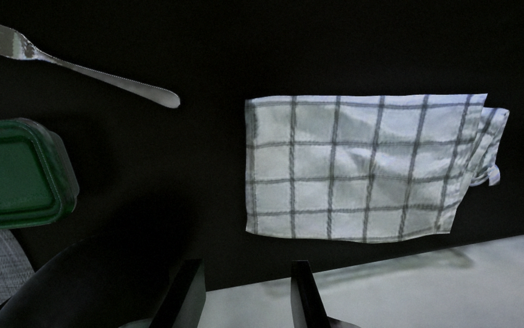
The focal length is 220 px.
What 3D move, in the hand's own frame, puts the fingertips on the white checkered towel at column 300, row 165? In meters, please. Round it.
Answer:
0.04 meters to the right, 0.02 meters up, 0.12 meters forward.
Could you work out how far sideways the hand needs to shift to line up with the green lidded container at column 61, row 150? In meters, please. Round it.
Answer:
0.17 meters to the left.
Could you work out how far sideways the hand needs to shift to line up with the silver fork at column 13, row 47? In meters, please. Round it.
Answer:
0.19 meters to the left.
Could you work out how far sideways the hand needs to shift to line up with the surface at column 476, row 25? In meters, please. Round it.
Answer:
0.18 meters to the right.
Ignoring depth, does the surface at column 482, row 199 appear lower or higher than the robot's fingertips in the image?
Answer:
Higher.
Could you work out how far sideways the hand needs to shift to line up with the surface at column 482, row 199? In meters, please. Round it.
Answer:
0.24 meters to the right.
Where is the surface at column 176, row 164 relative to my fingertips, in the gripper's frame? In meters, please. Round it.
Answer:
0.08 meters to the left, 0.02 meters up, 0.12 meters forward.
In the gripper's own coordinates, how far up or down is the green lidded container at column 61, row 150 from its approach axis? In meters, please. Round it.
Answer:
0.03 meters up.
